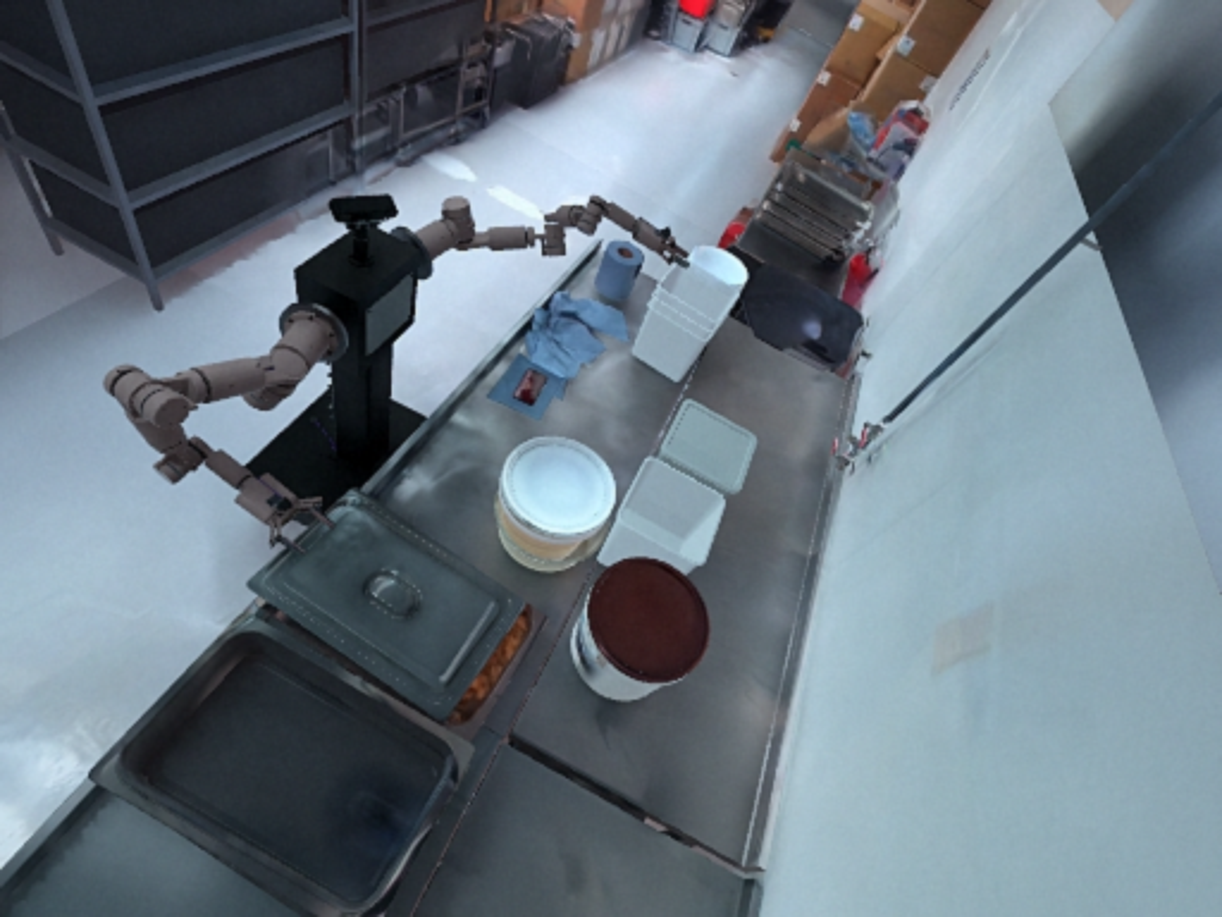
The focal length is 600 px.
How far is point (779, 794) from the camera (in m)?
1.36
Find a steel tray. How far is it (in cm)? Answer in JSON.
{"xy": [426, 751], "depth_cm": 120.3}
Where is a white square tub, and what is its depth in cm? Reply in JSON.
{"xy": [686, 509], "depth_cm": 167.0}
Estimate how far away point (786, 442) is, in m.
2.15
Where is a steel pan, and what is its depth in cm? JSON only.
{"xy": [268, 734], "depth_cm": 115.9}
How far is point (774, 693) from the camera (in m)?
1.56
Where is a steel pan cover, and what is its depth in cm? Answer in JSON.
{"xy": [418, 598], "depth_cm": 135.1}
